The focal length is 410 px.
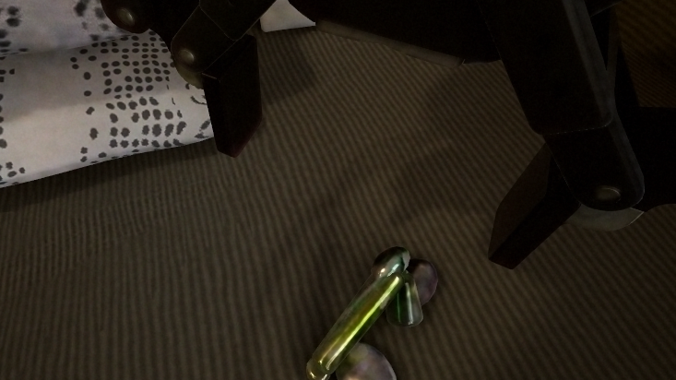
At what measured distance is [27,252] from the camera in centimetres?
27.7

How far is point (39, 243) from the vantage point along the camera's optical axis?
0.281 m

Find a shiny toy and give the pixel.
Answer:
(342, 353)

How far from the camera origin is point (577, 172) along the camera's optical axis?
86 mm

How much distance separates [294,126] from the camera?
35.1 centimetres

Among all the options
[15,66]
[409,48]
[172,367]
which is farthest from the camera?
[15,66]

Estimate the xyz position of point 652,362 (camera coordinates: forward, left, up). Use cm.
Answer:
(27.1, -18.0, -9.9)

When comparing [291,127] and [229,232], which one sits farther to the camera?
[291,127]

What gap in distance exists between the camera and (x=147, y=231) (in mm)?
289

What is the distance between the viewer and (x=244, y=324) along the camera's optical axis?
0.841 feet

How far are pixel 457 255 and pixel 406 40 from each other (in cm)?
24.0

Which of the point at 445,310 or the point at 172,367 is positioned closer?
the point at 172,367

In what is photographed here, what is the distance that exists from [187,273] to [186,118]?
0.112 meters

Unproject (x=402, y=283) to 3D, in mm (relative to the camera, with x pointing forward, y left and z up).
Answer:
(244, -35, -53)

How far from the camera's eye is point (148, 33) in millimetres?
316

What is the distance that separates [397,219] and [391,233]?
1.3 centimetres

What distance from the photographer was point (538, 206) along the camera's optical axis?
101 mm
